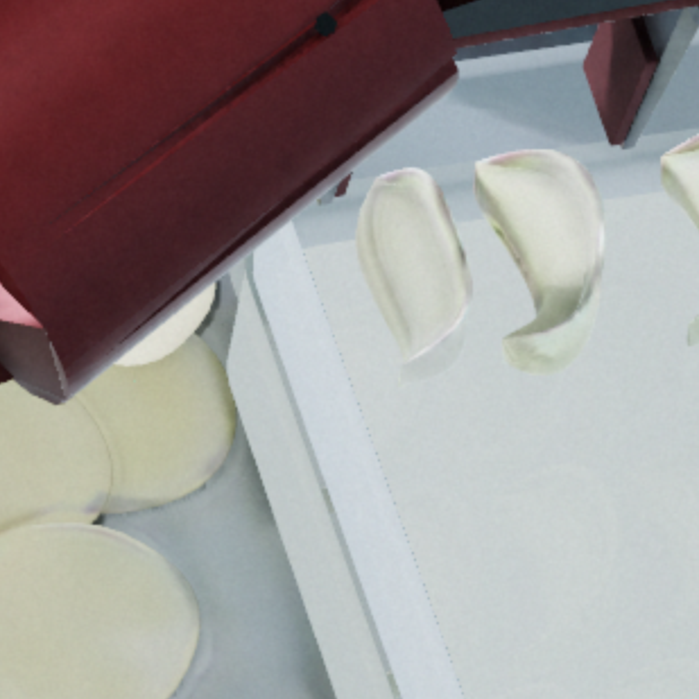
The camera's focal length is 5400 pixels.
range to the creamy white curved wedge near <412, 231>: 1364 mm.
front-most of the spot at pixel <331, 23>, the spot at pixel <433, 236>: The spot at pixel <331, 23>.
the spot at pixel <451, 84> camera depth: 989 mm.
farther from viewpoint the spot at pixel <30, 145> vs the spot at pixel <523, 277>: The spot at pixel <523, 277>.
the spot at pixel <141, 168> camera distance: 949 mm.
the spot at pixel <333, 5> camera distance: 960 mm.
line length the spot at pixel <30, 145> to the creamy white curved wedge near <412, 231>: 427 mm.
